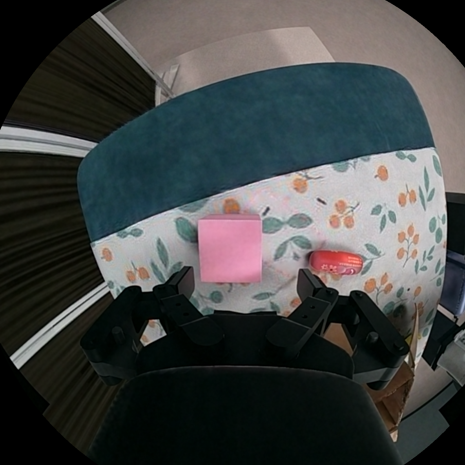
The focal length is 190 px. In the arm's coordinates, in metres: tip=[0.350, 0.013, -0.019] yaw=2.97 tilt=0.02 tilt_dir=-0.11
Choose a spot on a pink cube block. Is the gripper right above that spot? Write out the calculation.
Pink cube block: at (223, 252)
Where the gripper would land: (247, 258)
Offset right in the image: about -0.026 m
Offset up in the image: about 0.007 m
Image right, in the arm's axes = (cos(yaw), sin(yaw)) = (cos(2.97), sin(2.97)) = (-0.985, 0.171)
Image up, in the arm's axes = (-sin(yaw), cos(yaw)) = (-0.171, -0.985)
Move = offset right * image right + offset up * image up = -0.026 * (-0.985, 0.171) + 0.007 * (-0.171, -0.985) = (0.024, -0.011) m
New position = tip + move = (0.350, 0.013) + (0.024, -0.011) = (0.374, 0.002) m
Distance to move = sqrt(0.024^2 + (-0.011)^2) = 0.026 m
Lined up (within 0.02 m)? 0.026 >= 0.02, so no
